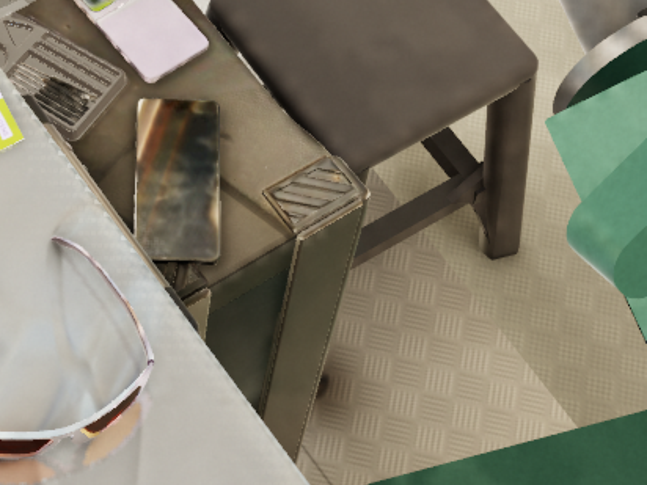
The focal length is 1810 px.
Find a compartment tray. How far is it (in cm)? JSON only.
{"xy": [77, 65], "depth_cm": 165.7}
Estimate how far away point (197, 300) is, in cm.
154.8
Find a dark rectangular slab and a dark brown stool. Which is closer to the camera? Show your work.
Dark rectangular slab: pixel (175, 217), depth ≈ 157.8 cm
Dark brown stool: pixel (380, 41), depth ≈ 204.0 cm
Compare the depths: 157.8 < 204.0
Answer: dark rectangular slab
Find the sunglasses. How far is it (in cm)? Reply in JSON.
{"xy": [21, 446], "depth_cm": 120.5}
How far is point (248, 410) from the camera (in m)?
1.243
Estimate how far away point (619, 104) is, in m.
1.118
